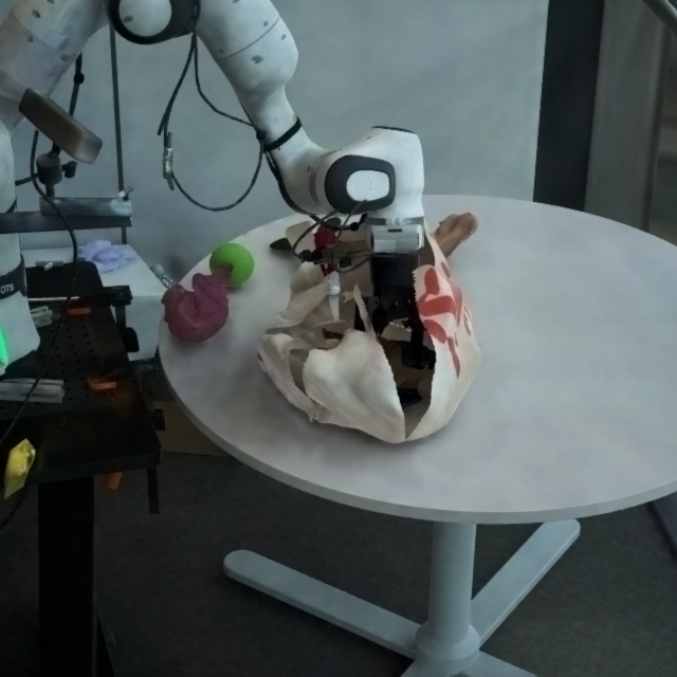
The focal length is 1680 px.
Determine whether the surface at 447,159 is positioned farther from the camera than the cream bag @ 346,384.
Yes
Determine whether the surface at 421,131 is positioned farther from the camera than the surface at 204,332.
Yes
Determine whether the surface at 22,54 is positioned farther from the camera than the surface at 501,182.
No
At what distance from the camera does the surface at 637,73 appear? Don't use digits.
Three hundred ninety-five centimetres
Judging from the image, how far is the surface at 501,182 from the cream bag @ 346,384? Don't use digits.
One hundred seventy-six centimetres
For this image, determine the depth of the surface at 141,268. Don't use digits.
Three hundred eighty-four centimetres
